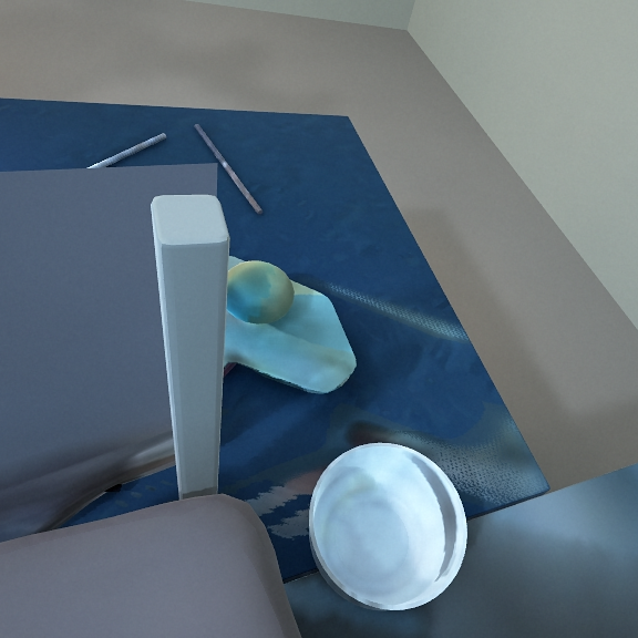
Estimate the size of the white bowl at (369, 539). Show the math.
Physical size ~ 12.6 cm
Edges: (388, 443), (388, 610)
Apparent size = 610 - 443 = 167 px
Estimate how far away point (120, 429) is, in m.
0.32
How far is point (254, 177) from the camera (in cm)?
70.9
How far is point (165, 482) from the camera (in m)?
0.43
